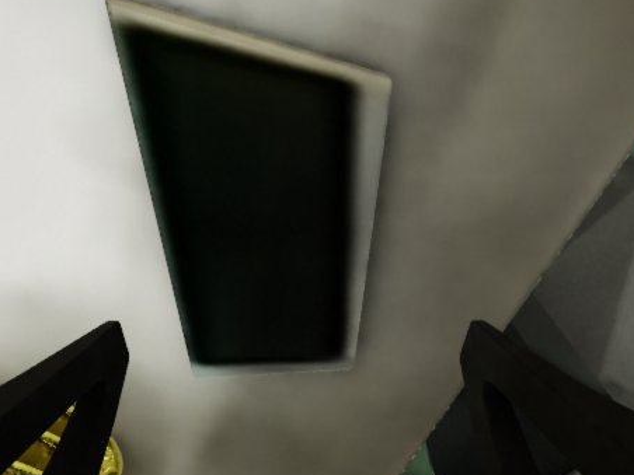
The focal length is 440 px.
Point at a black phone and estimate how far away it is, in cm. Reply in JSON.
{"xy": [282, 116], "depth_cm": 14.0}
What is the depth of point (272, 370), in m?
0.200
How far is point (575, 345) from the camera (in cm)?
50.5
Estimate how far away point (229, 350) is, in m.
0.194
